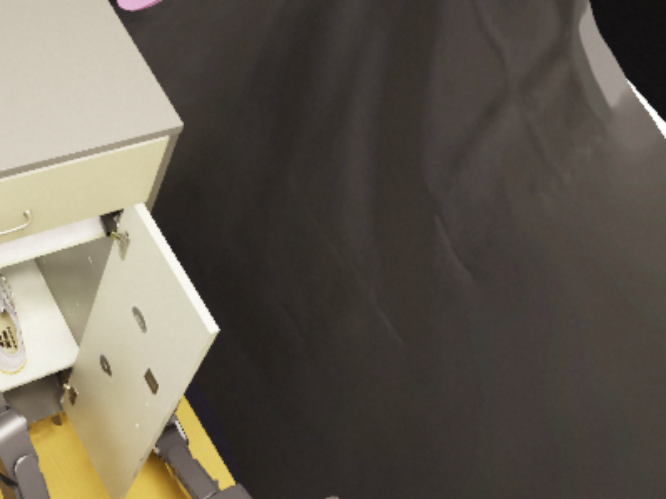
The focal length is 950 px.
**Question:** Find the depth of point column 149, row 309. Measure in metres. Leave out the unit.
**Answer:** 1.48

**Question:** distance from point column 69, row 486 to point column 162, row 109 (metres)? Leave out the unit.
**Answer:** 1.08

**Question:** is the camera less than 3.4 metres away from point column 20, row 324
Return a boolean.
**Answer:** true

**Question:** depth from camera for point column 64, row 132
Measure in metres. Leave out the unit.
**Answer:** 1.21

**Question:** Let me know the depth of point column 187, row 408. Measure in metres. Leave out the unit.
**Answer:** 2.24

